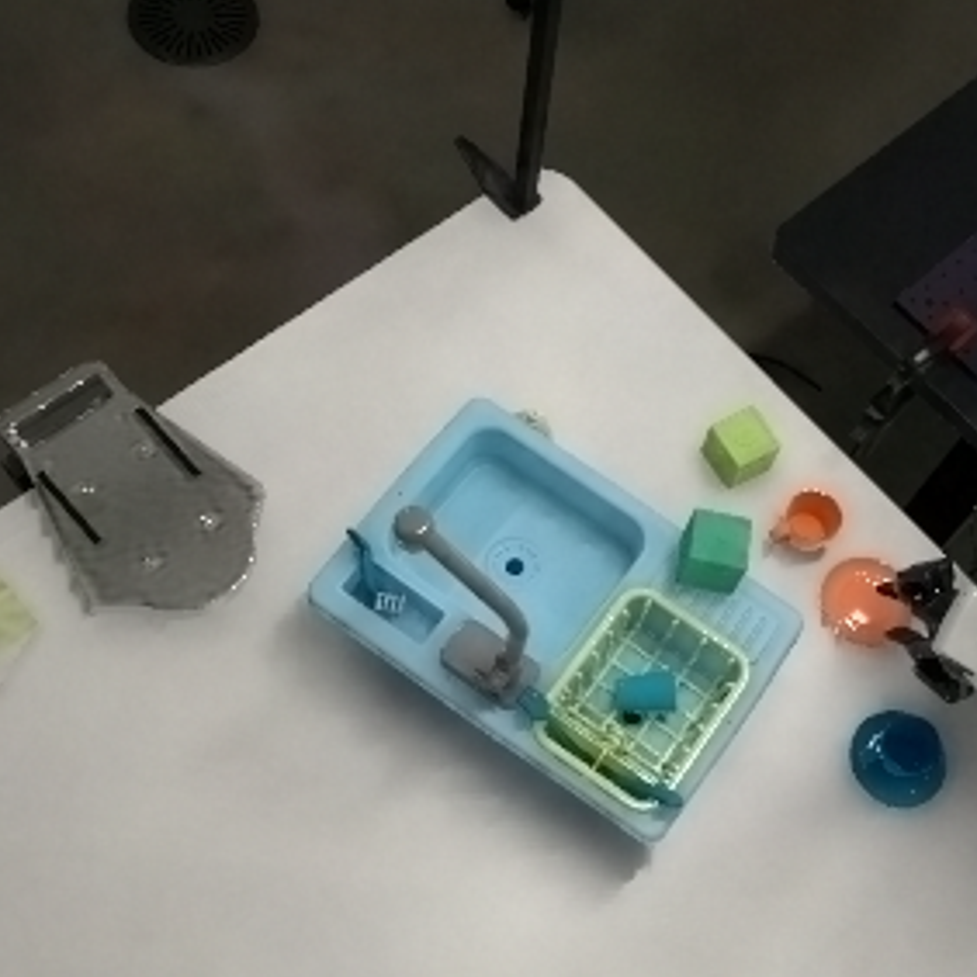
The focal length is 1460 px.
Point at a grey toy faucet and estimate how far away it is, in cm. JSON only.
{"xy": [414, 531], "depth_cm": 113.0}
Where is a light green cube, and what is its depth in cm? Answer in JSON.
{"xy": [736, 441], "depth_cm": 147.7}
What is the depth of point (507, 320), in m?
1.554
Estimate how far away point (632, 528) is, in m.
1.390
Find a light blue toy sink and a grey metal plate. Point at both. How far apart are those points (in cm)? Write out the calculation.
Light blue toy sink: pixel (504, 462), depth ≈ 143.8 cm
Grey metal plate: pixel (109, 507), depth ≈ 138.7 cm
Difference across the image ≈ 37.4 cm
Depth difference = 143.8 − 138.7 = 5.1 cm
Total distance = √(difference across the image² + depth difference²) = √(37.4² + 5.1²) = 37.7 cm
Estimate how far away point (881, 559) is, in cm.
151.2
